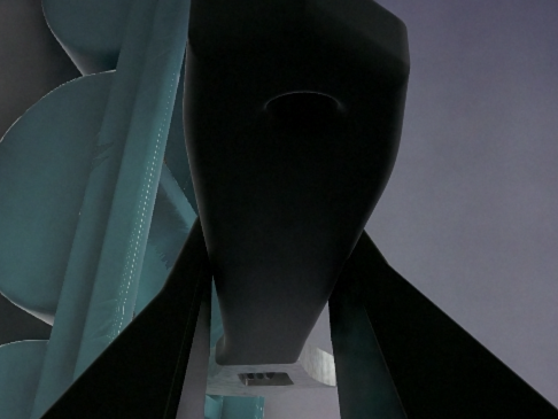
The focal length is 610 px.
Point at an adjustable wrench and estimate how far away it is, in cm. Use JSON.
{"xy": [256, 152], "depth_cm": 7.1}
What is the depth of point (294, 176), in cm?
7.5
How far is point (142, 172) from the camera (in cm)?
22.1
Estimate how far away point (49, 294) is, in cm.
23.1
